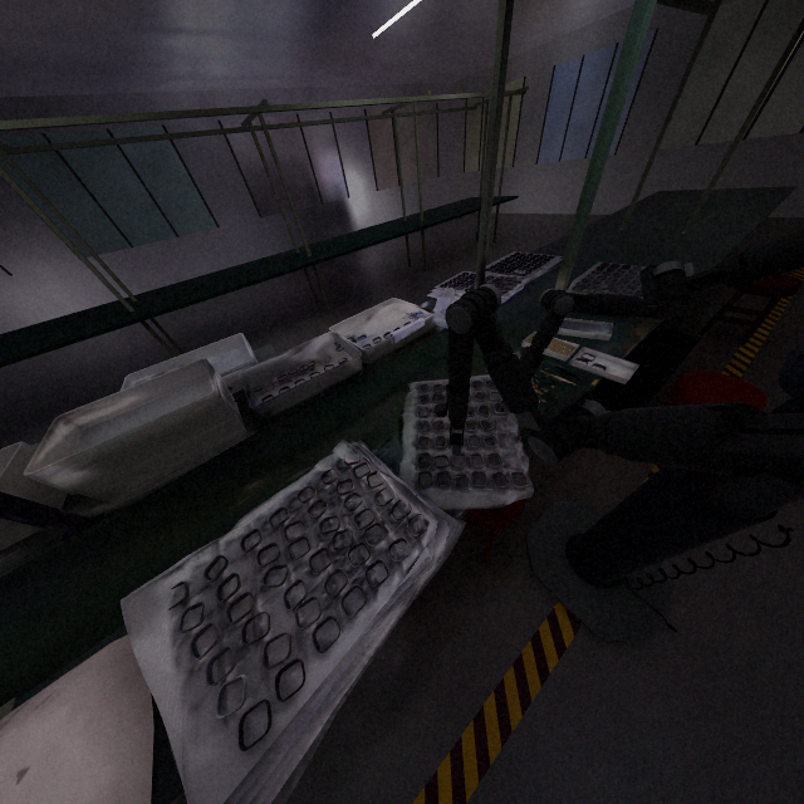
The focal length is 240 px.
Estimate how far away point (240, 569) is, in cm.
56.5
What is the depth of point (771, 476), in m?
0.447
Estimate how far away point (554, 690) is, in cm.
88.8
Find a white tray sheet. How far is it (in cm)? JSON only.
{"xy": [495, 499], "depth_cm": 66.6}
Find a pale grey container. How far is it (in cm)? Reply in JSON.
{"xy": [81, 459], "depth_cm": 71.2}
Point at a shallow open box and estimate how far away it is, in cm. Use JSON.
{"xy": [568, 329], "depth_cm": 116.2}
